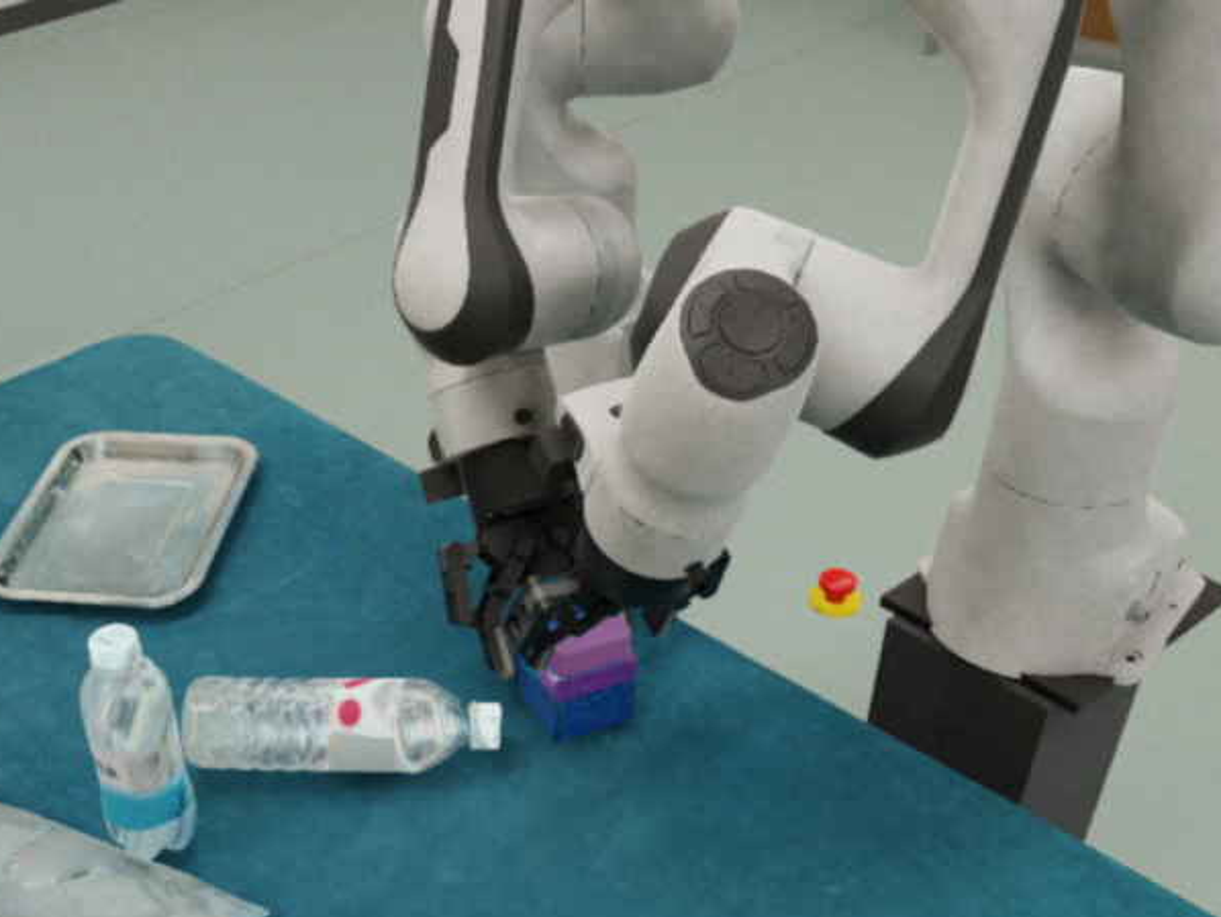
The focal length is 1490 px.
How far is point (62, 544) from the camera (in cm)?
127.9
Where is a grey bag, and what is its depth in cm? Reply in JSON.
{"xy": [23, 901], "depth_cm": 92.9}
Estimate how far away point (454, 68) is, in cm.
88.9
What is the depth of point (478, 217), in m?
0.89
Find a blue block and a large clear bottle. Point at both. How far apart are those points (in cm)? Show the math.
Blue block: pixel (619, 703), depth ≈ 105.8 cm
Large clear bottle: pixel (429, 730), depth ≈ 100.1 cm
Gap across the image ≈ 13.7 cm
Depth gap = 105.8 - 100.1 = 5.7 cm
Distance = √(gap across the image² + depth gap²) = √(13.7² + 5.7²) = 14.8 cm
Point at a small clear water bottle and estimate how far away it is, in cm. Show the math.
Position in the image: (137, 738)
Edge pixels: (96, 765), (181, 746)
Span in the image = √((181 - 96)² + (765 - 746)²) = 87 px
Physical span ≈ 5.4 cm
Distance = focal length × physical span / span in the image = 1490 × 5.4 / 87 = 92.5 cm
